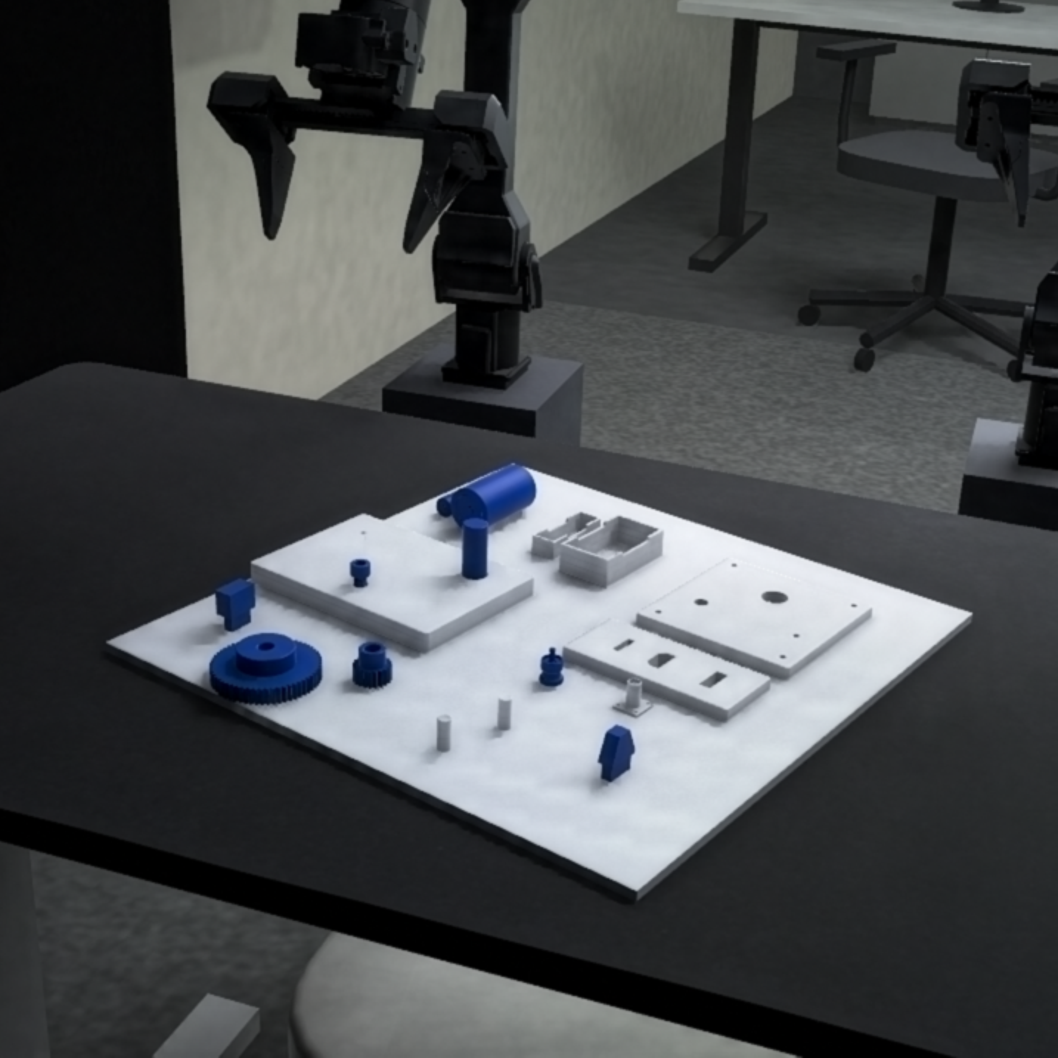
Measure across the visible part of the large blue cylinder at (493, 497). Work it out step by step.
Actual size ≈ 6.6 cm
Edges: (454, 517), (534, 478)
Size in pixels = sqrt((534 - 454)^2 + (517 - 478)^2) = 89 px
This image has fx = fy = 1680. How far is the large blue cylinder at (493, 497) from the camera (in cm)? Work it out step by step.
Distance = focal length * actual size / size in pixels = 1680 * 6.6 / 89 = 124.6 cm
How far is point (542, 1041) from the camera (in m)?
1.373
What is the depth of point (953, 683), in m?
1.017
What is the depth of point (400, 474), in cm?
127.1
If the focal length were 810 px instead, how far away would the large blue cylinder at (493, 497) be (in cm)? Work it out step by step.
Distance = focal length * actual size / size in pixels = 810 * 6.6 / 89 = 60.1 cm
